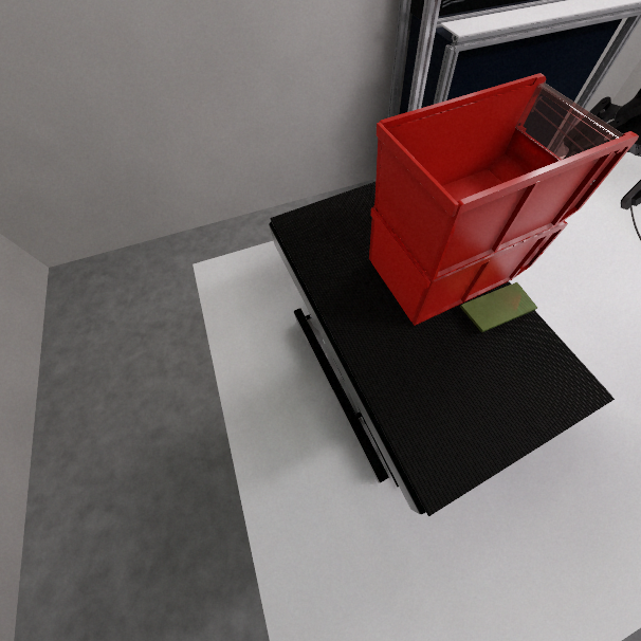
Checking: how far is the red holder seen at 405,289 from my camera right now, in centimetres? Answer in a sentence.
Answer:
I'd estimate 28.8 cm.
The lift seen at 480,390 to the red bin seen at 474,200, how far, in centimetres? Tell me briefly.
Answer:
18.5 cm
Estimate the distance that separates the red holder seen at 405,289 and pixel 83,353. Use centimetres. Answer in a sentence.
Answer:
It comes to 180.2 cm.
How far away from the viewer does the red bin seen at 474,200 sit, in centimetres? Tell me briefly.
Answer:
Around 17.2 cm.
Check which of the lift seen at 480,390 and pixel 166,394 is farther from the camera. Answer in a sentence.
Answer:
It would be pixel 166,394.
Between pixel 143,180 and pixel 370,563, what's the distance, in centimetres? Tell me briefly.
Answer:
Just about 194.3 cm.
